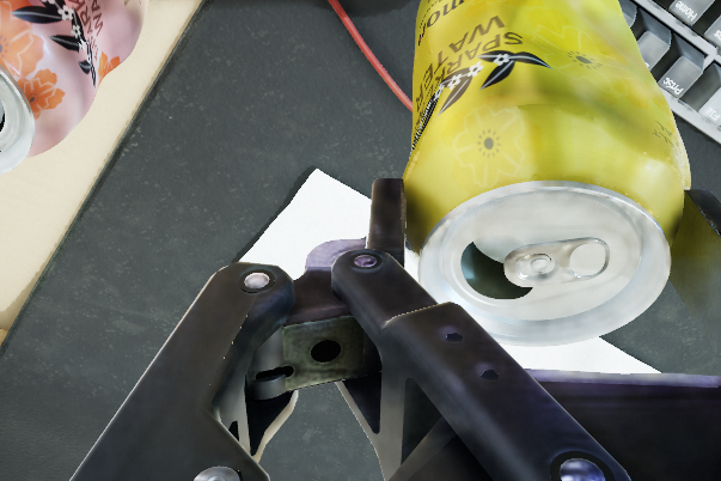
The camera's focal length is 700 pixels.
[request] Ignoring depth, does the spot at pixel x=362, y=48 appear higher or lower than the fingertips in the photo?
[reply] higher
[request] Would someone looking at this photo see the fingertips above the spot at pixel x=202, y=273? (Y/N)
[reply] Y
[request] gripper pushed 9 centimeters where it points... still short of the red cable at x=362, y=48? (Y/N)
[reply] Y
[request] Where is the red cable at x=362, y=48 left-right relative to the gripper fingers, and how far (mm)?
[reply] 50 millimeters to the left
